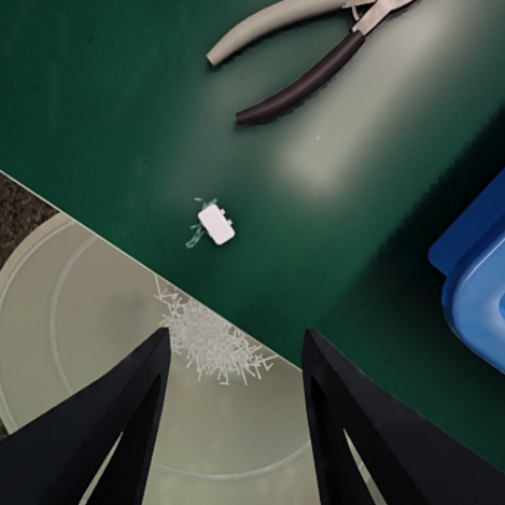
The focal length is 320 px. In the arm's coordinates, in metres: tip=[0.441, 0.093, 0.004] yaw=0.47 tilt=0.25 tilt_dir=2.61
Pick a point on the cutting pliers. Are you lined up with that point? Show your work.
Cutting pliers: at (323, 69)
Where the gripper would land: (260, 255)
Gap right in the image ≈ 0.027 m
Gap up in the image ≈ 0.106 m
Image right, in the arm's axes = (cos(yaw), sin(yaw)) = (cos(0.47), sin(0.47)) = (0.892, 0.453)
Image up, in the arm's axes = (-sin(yaw), cos(yaw)) = (-0.453, 0.892)
Move = gap right × image right + gap up × image up = 0.027 × (0.892, 0.453) + 0.106 × (-0.453, 0.892) = (-0.024, 0.107) m
Target = tip + move = (0.441, 0.093) + (-0.024, 0.107) = (0.417, 0.200) m
Length of the move = √((-0.024)² + 0.107²) = 0.110 m
Lined up (within 0.02 m)? 0.110 ≥ 0.02, so no
